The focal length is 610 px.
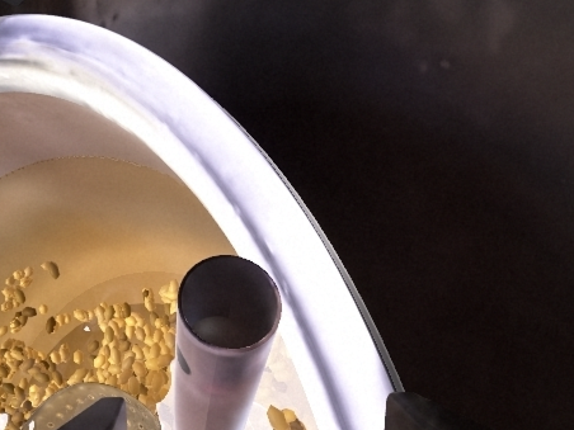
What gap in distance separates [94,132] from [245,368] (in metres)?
0.27

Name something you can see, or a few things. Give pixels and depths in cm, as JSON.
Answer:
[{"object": "metallic utensil", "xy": [213, 367], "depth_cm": 13.0}]

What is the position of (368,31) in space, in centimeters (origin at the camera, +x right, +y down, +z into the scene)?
(5.1, -12.1, 43.3)

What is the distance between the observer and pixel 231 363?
0.13m

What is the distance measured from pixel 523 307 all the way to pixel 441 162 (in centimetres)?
9.7

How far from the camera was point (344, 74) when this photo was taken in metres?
0.44

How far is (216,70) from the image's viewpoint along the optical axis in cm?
50.5

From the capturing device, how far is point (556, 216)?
13.54 inches

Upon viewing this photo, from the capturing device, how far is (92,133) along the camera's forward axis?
1.195 feet

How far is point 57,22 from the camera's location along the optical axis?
286 millimetres

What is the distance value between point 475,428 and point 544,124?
30.0cm

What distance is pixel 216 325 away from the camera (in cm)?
15.7

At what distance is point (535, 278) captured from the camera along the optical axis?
34.2 centimetres

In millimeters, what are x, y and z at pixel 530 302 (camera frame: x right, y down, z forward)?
(125, 48, 341)
